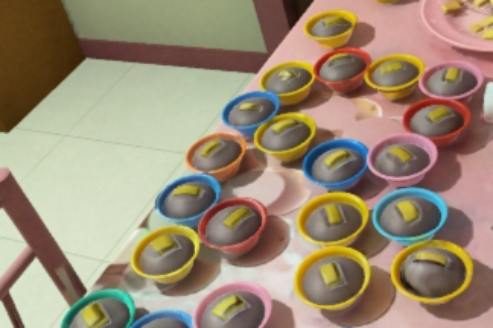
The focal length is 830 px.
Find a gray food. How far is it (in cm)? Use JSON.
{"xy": [442, 114], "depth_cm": 95.2}
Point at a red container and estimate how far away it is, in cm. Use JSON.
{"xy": [344, 78], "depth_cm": 106.7}
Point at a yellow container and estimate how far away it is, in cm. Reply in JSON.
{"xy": [347, 199], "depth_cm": 89.3}
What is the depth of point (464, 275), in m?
0.776
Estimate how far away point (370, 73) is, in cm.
106.8
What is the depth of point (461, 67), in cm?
103.7
